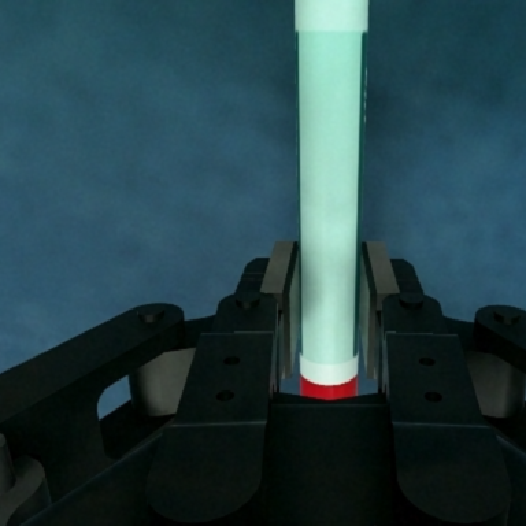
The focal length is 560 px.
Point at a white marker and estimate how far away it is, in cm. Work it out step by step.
Pixel: (343, 52)
Opposite edges: (297, 192), (362, 192)
Apparent size = 362 - 297 = 65 px
Physical size ≈ 1.6 cm
Distance from the camera = focal length * physical size / apparent size = 560 * 1.6 / 65 = 13.8 cm
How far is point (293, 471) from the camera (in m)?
0.072
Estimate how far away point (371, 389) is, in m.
0.250
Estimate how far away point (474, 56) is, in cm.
19.9
